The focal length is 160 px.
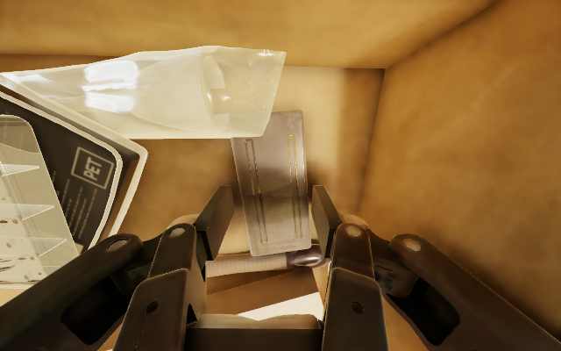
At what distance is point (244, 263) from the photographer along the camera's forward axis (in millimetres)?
121

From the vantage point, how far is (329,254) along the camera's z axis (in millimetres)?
77

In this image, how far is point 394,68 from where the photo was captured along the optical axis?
0.095 m

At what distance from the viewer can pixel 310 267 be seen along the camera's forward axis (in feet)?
0.405

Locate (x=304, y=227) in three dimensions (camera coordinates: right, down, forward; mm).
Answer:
(17, 36, 113)

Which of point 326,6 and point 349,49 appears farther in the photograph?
point 349,49

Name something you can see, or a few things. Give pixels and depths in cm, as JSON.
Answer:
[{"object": "flat grey case", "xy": [266, 211], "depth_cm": 10.7}]

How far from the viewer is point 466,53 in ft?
0.191

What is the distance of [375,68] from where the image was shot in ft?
0.339

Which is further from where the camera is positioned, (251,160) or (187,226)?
(251,160)

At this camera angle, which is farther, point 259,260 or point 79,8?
point 259,260

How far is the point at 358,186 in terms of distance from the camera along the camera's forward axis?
12.3 cm

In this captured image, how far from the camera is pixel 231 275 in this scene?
0.134m

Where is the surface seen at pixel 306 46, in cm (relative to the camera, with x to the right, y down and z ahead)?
(1.2, -5.9, 7.5)

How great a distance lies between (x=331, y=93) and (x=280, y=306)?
138 mm

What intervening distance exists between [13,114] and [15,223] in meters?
0.044

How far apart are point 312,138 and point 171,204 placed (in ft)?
0.351

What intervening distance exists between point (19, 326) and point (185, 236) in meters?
0.036
